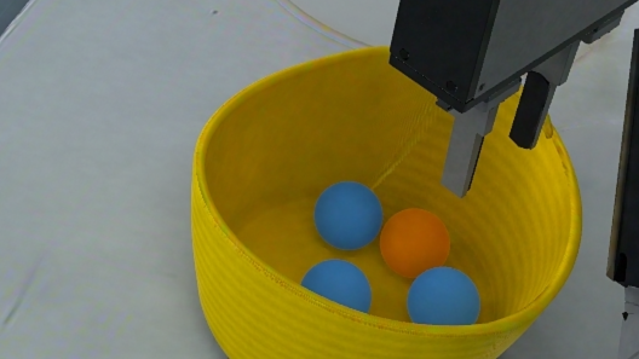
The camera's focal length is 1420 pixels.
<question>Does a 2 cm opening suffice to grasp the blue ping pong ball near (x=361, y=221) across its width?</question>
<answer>no</answer>
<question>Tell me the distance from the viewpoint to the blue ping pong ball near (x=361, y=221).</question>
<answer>About 80.2 cm.</answer>
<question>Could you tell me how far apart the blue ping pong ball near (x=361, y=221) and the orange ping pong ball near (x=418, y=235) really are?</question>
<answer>Around 3.3 cm.</answer>
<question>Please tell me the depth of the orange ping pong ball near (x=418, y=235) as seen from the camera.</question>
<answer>The depth is 79.1 cm.</answer>
